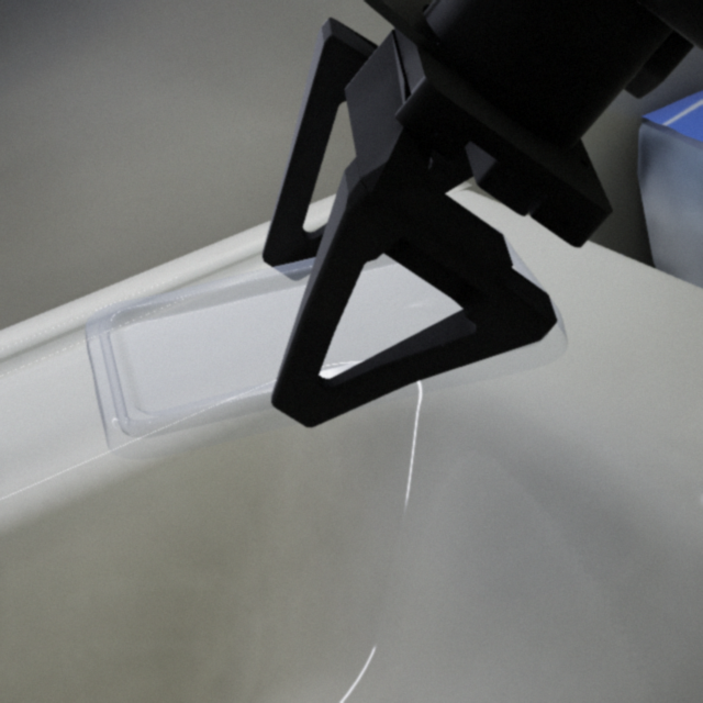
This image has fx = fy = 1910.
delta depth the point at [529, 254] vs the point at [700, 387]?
12.7 cm

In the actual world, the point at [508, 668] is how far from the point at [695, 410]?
11.7 cm

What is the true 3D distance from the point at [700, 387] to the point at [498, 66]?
23.4 cm

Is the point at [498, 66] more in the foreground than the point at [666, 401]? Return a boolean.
true

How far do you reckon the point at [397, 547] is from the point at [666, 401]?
12.8 cm

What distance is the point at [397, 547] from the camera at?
76.0 cm

